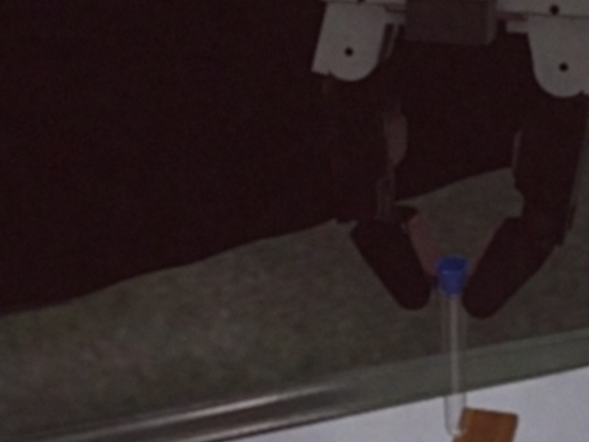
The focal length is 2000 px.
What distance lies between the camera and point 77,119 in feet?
7.295

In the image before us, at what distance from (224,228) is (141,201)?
0.118 m

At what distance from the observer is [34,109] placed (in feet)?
7.180

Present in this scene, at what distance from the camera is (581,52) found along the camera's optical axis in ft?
3.176

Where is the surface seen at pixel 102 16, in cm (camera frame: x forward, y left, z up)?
(216.5, 20.8, 22.0)

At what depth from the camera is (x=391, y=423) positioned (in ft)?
4.264

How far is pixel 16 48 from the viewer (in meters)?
2.139

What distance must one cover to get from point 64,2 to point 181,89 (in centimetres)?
17.9

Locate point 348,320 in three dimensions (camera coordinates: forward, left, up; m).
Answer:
(2.282, -0.062, -0.114)

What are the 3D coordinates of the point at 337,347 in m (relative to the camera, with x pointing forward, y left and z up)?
(2.248, -0.049, -0.142)

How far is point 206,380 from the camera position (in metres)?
2.224

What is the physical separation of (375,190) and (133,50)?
3.963 ft

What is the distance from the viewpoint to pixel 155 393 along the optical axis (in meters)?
2.216

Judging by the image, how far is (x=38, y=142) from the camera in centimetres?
221.6

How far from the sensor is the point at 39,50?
215.0 cm

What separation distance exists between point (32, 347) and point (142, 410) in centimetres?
21.5
